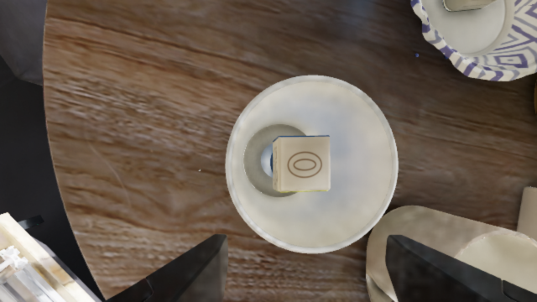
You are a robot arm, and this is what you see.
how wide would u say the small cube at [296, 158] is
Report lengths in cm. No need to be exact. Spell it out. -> three centimetres
